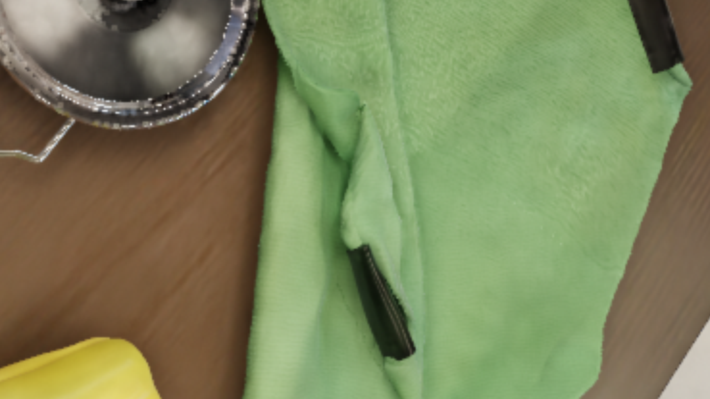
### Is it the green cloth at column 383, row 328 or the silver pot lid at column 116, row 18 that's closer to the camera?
The silver pot lid

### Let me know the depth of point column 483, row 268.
400 millimeters

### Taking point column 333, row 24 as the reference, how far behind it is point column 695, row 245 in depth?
103 millimeters

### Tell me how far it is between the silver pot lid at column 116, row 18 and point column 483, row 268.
186 millimeters

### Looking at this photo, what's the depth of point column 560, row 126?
426 millimeters

